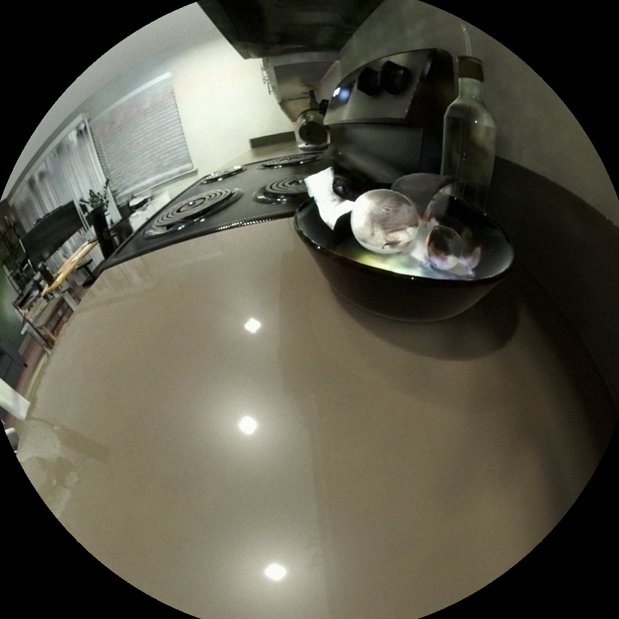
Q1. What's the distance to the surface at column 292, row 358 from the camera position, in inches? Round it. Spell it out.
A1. Five inches.

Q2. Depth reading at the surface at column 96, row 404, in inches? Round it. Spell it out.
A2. Five inches.

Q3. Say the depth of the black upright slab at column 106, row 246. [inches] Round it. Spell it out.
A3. Fifty-one inches.

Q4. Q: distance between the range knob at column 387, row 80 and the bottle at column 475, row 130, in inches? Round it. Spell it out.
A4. Six inches.

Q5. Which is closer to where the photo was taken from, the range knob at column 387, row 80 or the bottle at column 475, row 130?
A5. The bottle.

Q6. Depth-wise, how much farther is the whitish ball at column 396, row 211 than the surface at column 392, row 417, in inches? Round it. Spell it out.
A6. Two inches.

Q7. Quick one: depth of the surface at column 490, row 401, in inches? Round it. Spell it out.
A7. Four inches.

